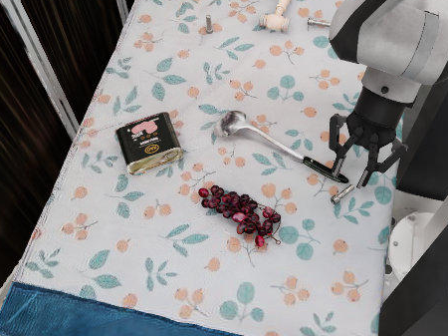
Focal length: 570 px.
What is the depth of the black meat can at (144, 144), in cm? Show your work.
Real span ~ 10.5 cm
Edge pixels: (121, 152), (176, 133)
Span in the image = sqrt((176 - 121)**2 + (152 - 133)**2) = 58 px
Distance = focal length * real span / span in the image = 570 * 10.5 / 58 = 103.2 cm
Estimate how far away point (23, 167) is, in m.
1.441
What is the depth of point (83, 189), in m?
1.045
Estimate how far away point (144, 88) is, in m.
1.159
